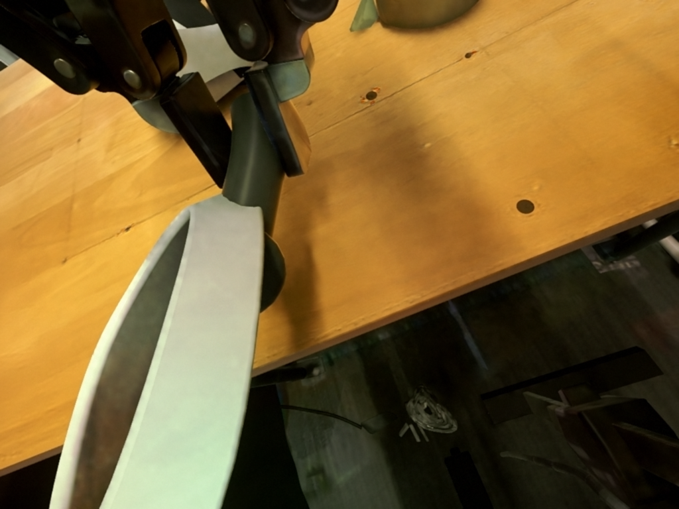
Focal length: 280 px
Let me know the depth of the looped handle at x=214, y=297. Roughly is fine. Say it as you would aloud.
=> Seven centimetres
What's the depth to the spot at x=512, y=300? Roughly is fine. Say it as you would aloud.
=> Eighty-nine centimetres
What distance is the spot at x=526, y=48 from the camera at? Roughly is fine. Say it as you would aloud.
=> Eighteen centimetres
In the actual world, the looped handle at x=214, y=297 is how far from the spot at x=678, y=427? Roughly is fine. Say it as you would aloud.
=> One hundred sixteen centimetres
